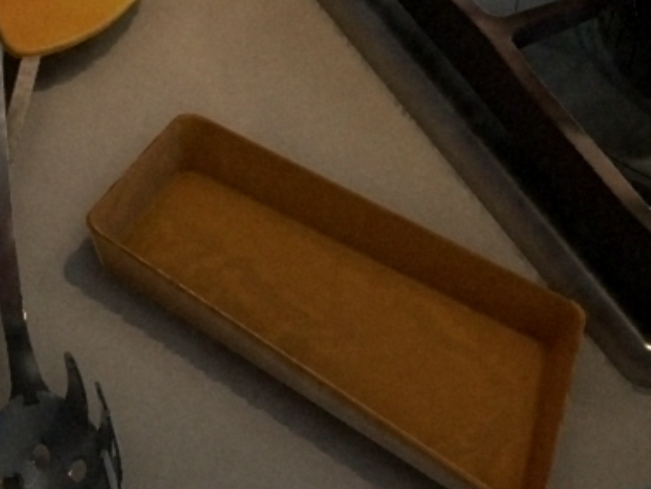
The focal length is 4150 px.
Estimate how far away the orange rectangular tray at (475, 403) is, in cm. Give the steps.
Real size ~ 17.1 cm
Edges: (138, 156), (560, 427)
Size in the image = sqrt((560 - 138)**2 + (427 - 156)**2) = 502 px
Depth = focal length * real size / size in the image = 4150 * 17.1 / 502 = 141.4 cm
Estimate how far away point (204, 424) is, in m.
1.326
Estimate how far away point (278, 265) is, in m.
1.384
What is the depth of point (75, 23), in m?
1.439
